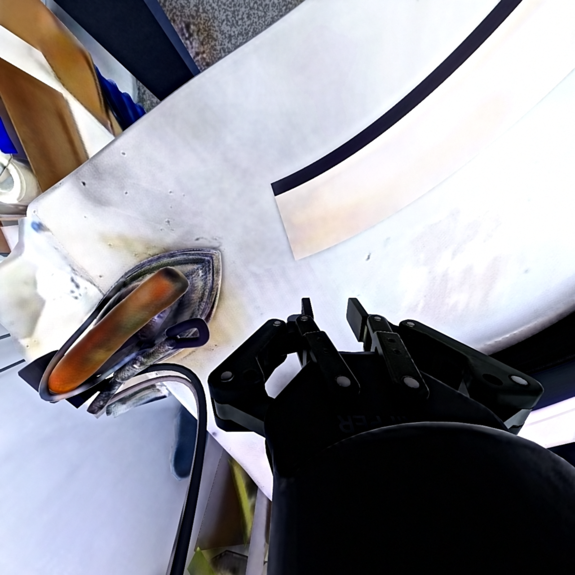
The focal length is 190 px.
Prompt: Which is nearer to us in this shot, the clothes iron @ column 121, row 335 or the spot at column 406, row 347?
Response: The spot at column 406, row 347

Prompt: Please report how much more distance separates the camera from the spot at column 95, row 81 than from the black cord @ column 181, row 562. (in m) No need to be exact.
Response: About 0.32 m

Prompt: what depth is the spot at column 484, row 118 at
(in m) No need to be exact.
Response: About 0.22 m

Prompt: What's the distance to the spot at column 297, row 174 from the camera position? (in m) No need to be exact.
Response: About 0.25 m

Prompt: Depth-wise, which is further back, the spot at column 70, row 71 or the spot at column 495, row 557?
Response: The spot at column 70, row 71

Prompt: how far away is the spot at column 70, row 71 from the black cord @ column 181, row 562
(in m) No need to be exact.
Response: About 0.99 m

